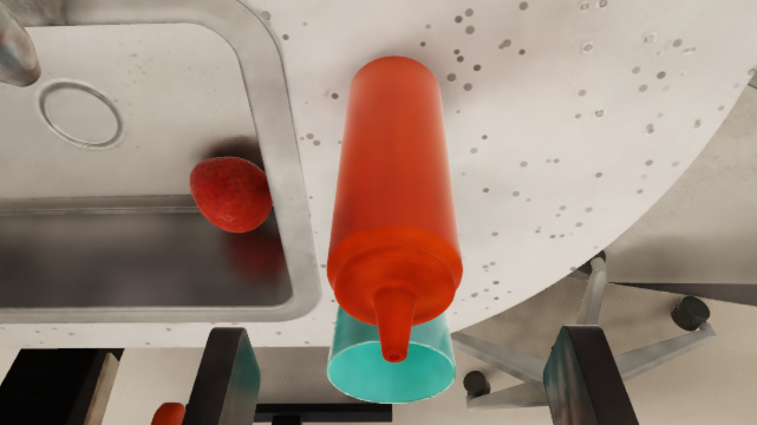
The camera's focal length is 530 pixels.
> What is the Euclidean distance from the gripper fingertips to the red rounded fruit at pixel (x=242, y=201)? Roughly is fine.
7 inches.
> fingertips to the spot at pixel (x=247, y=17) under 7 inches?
Yep.
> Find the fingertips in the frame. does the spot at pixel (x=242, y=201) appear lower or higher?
In the frame, the spot at pixel (x=242, y=201) appears higher than the fingertips.
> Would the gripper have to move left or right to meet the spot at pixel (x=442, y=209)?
Right.
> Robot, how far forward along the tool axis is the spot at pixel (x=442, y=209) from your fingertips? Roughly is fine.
1 inch.
